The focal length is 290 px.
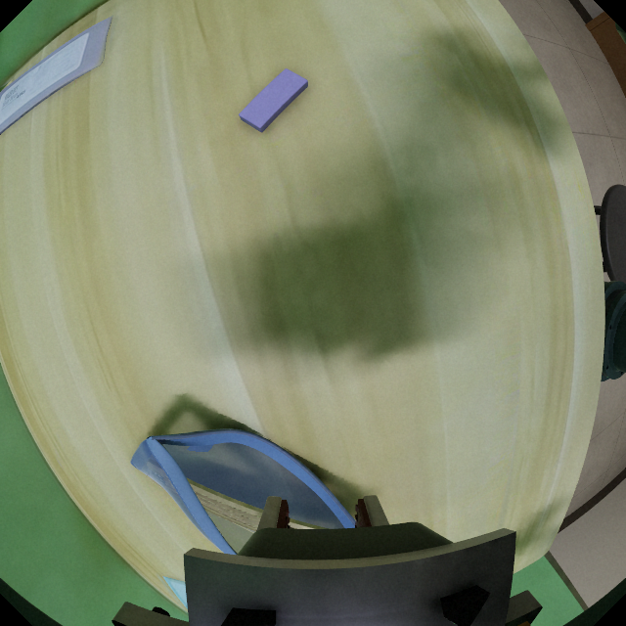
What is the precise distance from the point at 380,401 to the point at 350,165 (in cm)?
17.3

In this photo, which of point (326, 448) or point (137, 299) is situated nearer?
point (137, 299)

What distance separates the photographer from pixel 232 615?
1.2 cm

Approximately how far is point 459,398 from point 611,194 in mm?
817

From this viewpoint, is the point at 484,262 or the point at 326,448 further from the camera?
the point at 326,448

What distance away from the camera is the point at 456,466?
224 millimetres

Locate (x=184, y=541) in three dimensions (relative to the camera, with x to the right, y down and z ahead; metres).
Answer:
(-0.154, 0.273, 0.246)

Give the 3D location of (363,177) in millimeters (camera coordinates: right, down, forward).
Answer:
(34, -92, 181)

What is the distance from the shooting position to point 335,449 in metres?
0.218

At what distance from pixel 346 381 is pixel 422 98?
22.6 centimetres

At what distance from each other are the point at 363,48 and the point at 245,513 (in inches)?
15.10

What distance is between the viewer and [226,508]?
19.0cm

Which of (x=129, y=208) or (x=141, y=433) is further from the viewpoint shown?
(x=141, y=433)

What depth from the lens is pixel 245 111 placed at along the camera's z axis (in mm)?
162

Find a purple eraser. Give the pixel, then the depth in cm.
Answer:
(260,111), 16.3 cm

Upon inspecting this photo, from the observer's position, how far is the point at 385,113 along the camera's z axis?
171 mm

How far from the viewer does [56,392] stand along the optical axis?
211 millimetres

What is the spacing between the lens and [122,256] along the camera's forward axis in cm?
18.9
